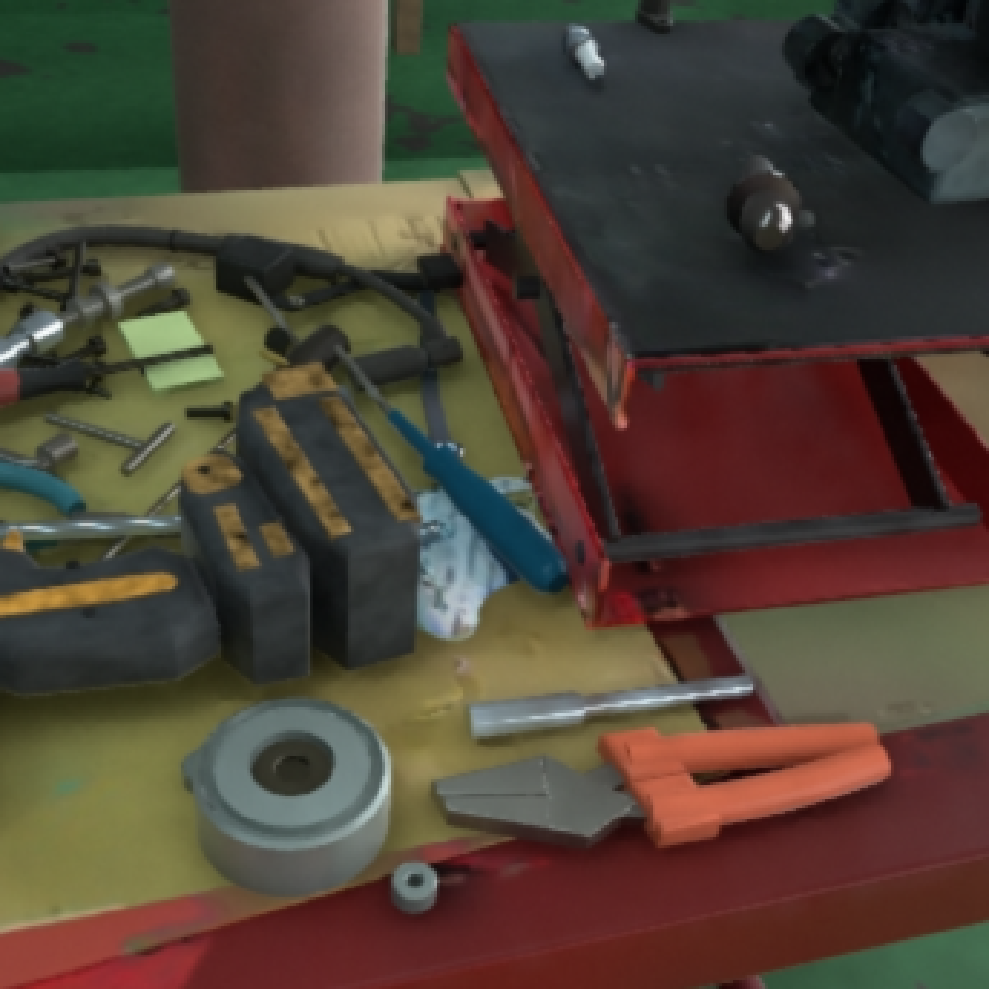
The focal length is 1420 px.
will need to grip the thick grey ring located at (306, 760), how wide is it 7.2 centimetres
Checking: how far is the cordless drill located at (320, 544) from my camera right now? 57.4 centimetres
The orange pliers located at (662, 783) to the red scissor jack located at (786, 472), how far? 23.2 centimetres
